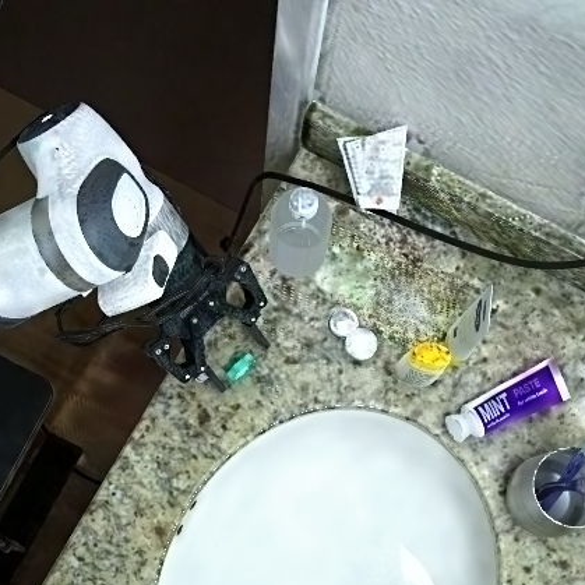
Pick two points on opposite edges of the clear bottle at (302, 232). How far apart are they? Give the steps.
Actual size ≈ 6.2 cm
Opposite edges: (269, 229), (329, 236)
Size in the image = √((329 - 269)² + (236 - 229)²) = 60 px
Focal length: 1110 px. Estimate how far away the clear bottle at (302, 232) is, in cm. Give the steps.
Depth = focal length × actual size / size in the image = 1110 × 6.2 / 60 = 114.7 cm
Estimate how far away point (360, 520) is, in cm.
132.4
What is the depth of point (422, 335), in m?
1.23
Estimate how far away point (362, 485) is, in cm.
131.9
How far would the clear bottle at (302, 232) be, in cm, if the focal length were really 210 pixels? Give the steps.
Depth = focal length × actual size / size in the image = 210 × 6.2 / 60 = 21.7 cm
